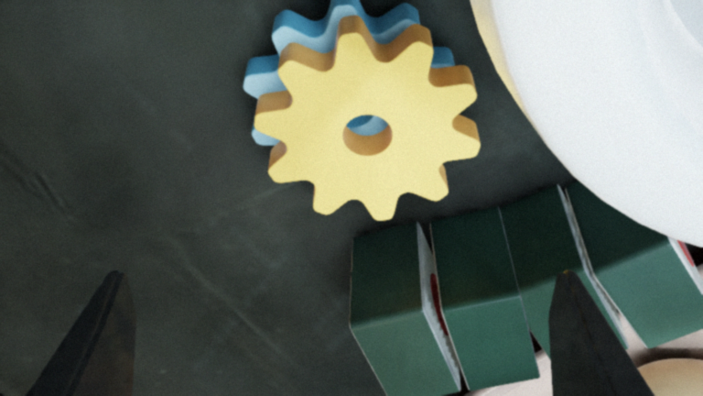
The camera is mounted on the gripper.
Estimate how far from the lens the yellow toy gear at (381,160) is. Answer in centimeters. No need to be exact.

approx. 19 cm

Estimate how far from the lens the green block at (498,352) is. Answer in centimeters. No need to be exact.

approx. 20 cm

Estimate how far from the lens the light blue toy gear at (313,31) is. Answer in centimeters. No need to be exact.

approx. 18 cm

Estimate how far from the lens pixel (420,8) is. Answer in centimeters. No need to be exact.

approx. 18 cm

Estimate how far from the lens pixel (470,123) is. Answer in centimeters. No need to be exact.

approx. 19 cm

Estimate how far from the lens pixel (561,324) is. Answer in centimeters. No need to be exact.

approx. 13 cm

The light blue toy gear at (313,31) to pixel (470,123), how far, in centimeters? No need to be exact.

approx. 4 cm

